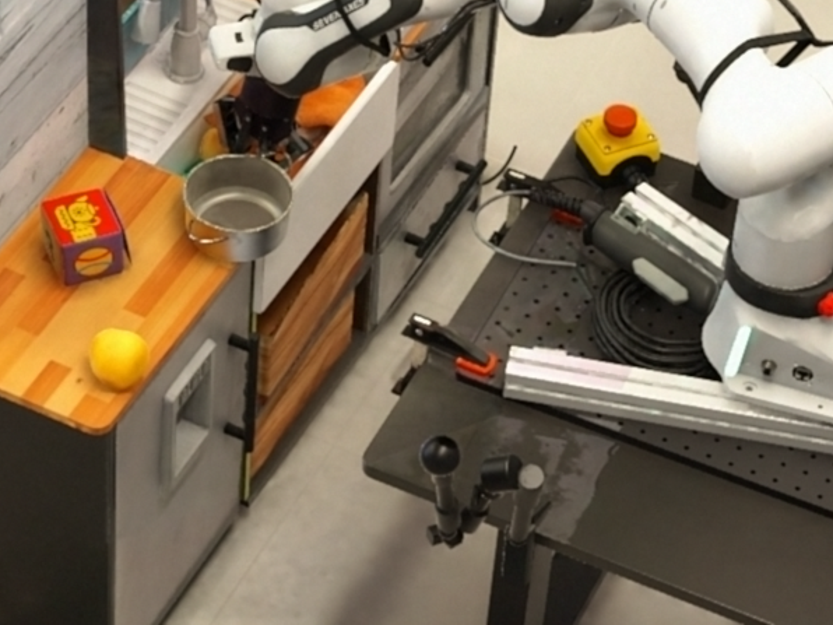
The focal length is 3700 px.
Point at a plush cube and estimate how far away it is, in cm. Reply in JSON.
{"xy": [92, 253], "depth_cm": 423.4}
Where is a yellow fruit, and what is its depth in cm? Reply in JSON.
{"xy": [109, 353], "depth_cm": 412.2}
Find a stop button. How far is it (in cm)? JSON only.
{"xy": [610, 137], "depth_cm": 424.8}
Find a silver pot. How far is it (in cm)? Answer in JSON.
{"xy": [229, 214], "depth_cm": 436.9}
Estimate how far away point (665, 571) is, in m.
3.852
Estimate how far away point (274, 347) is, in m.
4.586
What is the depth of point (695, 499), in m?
3.928
